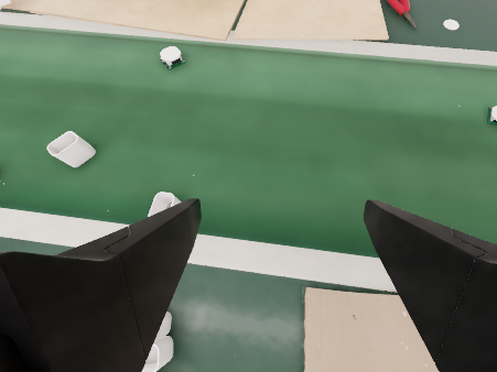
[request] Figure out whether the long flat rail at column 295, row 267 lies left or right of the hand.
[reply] right
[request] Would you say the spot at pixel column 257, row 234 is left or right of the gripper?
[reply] left
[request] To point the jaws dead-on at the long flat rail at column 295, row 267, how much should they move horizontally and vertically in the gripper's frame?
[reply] 0.032 metres right; 0.179 metres down
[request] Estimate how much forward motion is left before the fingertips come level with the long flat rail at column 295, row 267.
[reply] about 0.163 metres
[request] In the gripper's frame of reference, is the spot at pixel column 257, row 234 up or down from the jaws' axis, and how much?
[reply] 0.149 metres down
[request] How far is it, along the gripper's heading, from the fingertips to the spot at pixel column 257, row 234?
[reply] about 0.195 metres
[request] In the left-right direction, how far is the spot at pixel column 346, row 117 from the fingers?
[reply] 0.134 metres right
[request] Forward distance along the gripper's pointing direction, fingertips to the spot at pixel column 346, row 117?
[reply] about 0.339 metres
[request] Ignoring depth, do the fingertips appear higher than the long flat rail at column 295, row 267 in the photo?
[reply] yes
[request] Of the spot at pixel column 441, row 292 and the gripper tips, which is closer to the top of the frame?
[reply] the gripper tips
